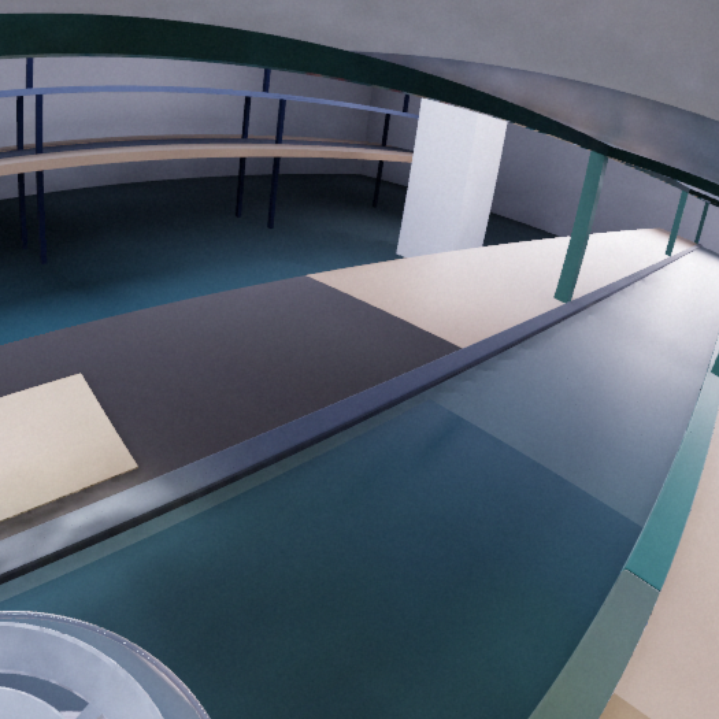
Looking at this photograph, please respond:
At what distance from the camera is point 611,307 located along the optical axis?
1432 mm

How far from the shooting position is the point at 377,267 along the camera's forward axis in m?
1.280

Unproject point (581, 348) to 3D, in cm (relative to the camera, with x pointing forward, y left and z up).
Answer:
(107.5, -46.7, 2.9)

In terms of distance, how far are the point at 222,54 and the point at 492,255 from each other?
1383 millimetres

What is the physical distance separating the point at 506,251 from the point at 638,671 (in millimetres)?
1516

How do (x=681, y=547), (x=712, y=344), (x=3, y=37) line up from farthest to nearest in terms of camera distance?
1. (x=712, y=344)
2. (x=681, y=547)
3. (x=3, y=37)

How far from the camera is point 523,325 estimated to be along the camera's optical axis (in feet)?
3.570

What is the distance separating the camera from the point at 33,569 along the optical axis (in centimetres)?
36.8

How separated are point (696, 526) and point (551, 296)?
0.857 metres

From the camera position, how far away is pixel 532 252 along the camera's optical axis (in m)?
1.826

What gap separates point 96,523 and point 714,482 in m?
0.826

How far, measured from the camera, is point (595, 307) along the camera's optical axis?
138.8 cm

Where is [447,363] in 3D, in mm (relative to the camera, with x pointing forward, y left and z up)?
(849, -139, -6)

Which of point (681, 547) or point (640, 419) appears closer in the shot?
point (681, 547)

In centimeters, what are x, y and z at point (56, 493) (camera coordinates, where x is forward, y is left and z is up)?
(44.6, 28.6, -12.7)

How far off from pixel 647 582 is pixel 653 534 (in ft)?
0.284

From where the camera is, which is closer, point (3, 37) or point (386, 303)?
point (3, 37)

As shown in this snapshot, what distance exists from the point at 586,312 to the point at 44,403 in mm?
1237

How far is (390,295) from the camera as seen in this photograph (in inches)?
43.94

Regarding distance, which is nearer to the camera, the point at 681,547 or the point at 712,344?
the point at 681,547

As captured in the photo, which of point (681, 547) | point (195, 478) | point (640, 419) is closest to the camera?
point (195, 478)

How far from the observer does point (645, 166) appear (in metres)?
1.104

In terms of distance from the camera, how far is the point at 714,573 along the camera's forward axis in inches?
20.28
